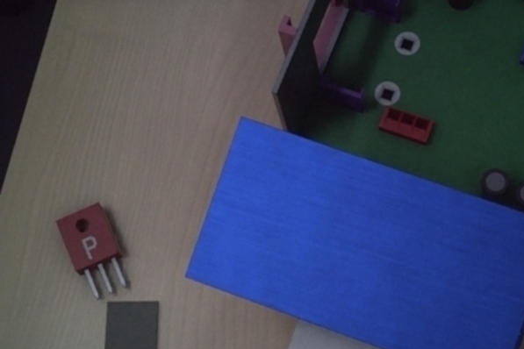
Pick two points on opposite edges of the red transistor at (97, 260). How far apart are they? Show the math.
Actual size ≈ 5.0 cm
Endpoints: (77, 211), (111, 293)
Size in the image = √((111 - 77)² + (293 - 211)²) = 89 px
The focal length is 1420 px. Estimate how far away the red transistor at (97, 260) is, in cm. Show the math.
Depth = focal length · actual size / size in the image = 1420 · 5.0 / 89 = 79.8 cm
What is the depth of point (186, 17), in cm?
83.4
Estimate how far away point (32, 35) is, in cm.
125.0
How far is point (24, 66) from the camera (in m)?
1.242
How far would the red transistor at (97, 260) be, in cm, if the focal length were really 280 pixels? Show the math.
Depth = focal length · actual size / size in the image = 280 · 5.0 / 89 = 15.7 cm
